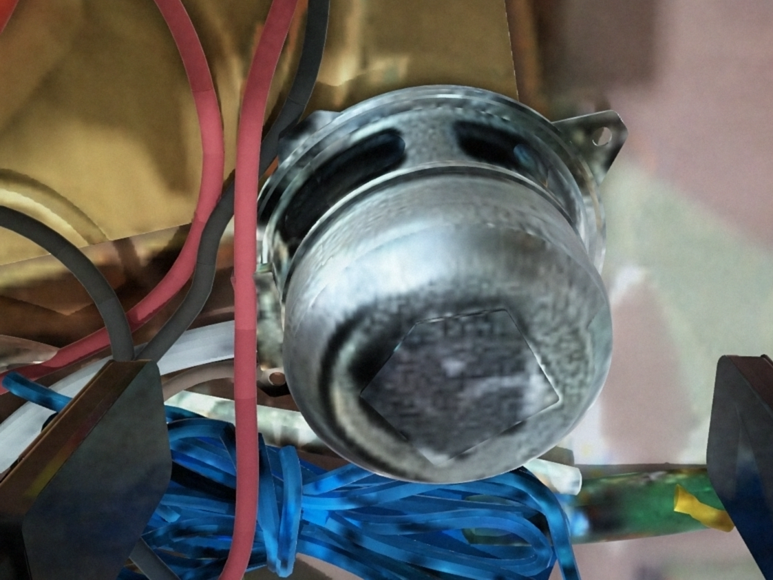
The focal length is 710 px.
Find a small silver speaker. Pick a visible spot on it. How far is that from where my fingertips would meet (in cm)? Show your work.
Where the fingertips would meet: pixel (438, 378), depth ≈ 12.1 cm
Small silver speaker: pixel (398, 207), depth ≈ 12.9 cm
Forward = object depth - fingertip depth = 12.9 - 12.1 = 0.8 cm
Right of the fingertips ≈ -0.7 cm
Down from the fingertips ≈ -2.9 cm
Distance = √(forward² + right² + down²) = √(0.8² + (-0.7)² + (-2.9)²) = 3.1 cm
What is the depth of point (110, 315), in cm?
15.9
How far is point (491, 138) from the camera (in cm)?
15.1
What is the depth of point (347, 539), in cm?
17.9
